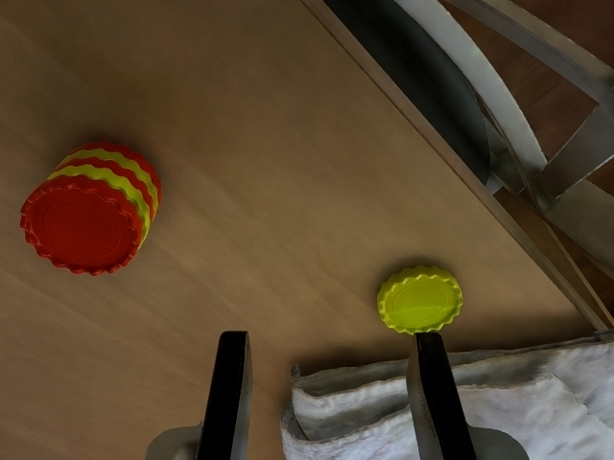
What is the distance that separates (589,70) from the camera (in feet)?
0.724

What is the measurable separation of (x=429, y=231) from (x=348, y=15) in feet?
0.840

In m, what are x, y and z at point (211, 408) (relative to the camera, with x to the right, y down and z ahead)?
(-0.021, 0.040, 0.111)

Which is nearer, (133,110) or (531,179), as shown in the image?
(133,110)

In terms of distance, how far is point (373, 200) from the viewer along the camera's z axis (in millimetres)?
172

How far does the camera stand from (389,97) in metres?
0.150

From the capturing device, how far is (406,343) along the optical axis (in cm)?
21.6

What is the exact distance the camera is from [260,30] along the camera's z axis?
0.450 ft

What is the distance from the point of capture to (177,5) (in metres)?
0.133

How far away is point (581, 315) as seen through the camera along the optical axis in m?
0.208

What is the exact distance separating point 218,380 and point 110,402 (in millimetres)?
148

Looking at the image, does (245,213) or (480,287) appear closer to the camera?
(245,213)

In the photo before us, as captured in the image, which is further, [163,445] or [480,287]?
[480,287]

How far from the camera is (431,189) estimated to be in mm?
169

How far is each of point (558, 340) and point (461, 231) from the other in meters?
0.081

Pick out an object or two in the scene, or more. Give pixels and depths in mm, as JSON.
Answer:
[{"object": "red disc", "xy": [111, 235], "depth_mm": 144}, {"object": "yellow disc", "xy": [407, 310], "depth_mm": 197}]

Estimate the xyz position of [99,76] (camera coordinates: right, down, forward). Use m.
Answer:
(-0.060, -0.044, 0.144)

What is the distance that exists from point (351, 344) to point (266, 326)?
38 millimetres
